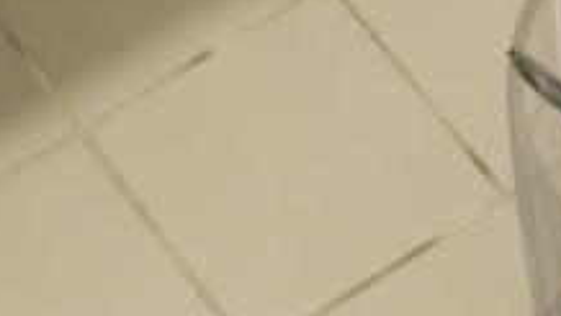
Compute the depth of the point at (212, 181) in camera coordinates. No need to be exact.
It's 1.4 m away.

Checking: how far is the point at (469, 209) from my camera right now? No need to be exact.
The depth is 1.4 m.

What's the camera depth reading for the point at (88, 26)? No need to be exact.
Approximately 1.5 m.

Under 4 m from the camera, the point at (500, 109)? (Y/N)
Y.

Quick one: depth of the point at (384, 55)? No need to be exact.
About 1.4 m.

The point at (256, 47): less than 2 m from camera? (Y/N)
Y.

Estimate the true distance between the point at (256, 47) and the point at (500, 109). No need to be exact.
The distance is about 0.1 m.

